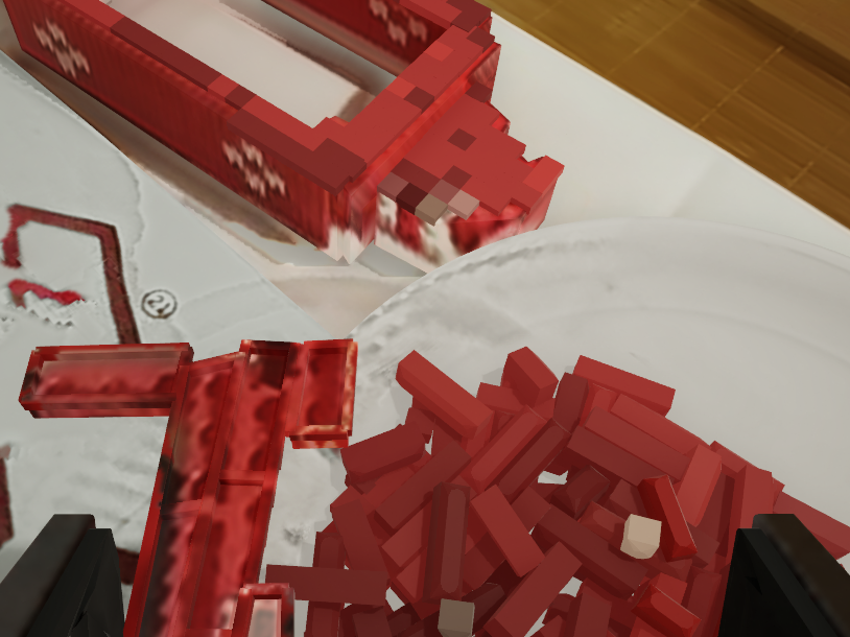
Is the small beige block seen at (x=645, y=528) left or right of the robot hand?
right

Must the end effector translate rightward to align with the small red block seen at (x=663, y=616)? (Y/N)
Y.

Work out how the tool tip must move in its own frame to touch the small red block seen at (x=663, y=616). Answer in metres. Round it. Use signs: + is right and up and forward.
[0.04, -0.04, 0.05]

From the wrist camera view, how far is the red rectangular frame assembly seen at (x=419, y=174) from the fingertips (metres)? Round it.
0.12

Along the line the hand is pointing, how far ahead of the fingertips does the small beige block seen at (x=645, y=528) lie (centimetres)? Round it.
6

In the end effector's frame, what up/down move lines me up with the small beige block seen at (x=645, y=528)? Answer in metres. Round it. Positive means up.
-0.03

